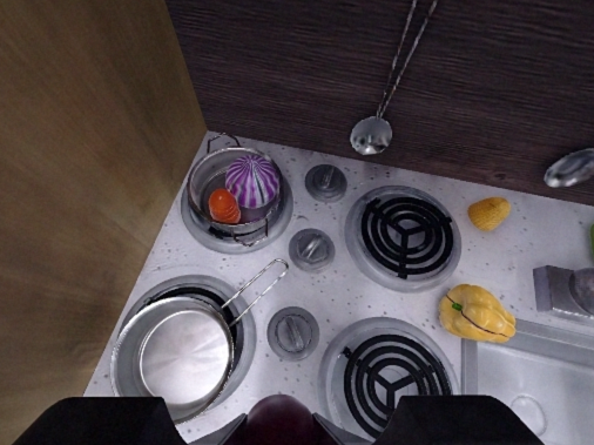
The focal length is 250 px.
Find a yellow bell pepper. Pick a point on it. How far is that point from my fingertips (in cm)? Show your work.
Where the fingertips would meet: at (277, 419), depth ≈ 14.3 cm
Yellow bell pepper: at (468, 301), depth ≈ 22.9 cm
Forward = object depth - fingertip depth = 22.9 - 14.3 = 8.6 cm
Right of the fingertips ≈ 17.0 cm
Down from the fingertips ≈ -5.4 cm
Distance = sqrt(forward^2 + right^2 + down^2) = sqrt(8.6^2 + 17.0^2 + (-5.4)^2) = 19.8 cm
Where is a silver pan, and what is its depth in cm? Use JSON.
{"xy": [153, 357], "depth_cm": 22.8}
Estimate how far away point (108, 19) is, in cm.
17.3
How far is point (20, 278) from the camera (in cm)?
15.8
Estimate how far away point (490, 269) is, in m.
0.288
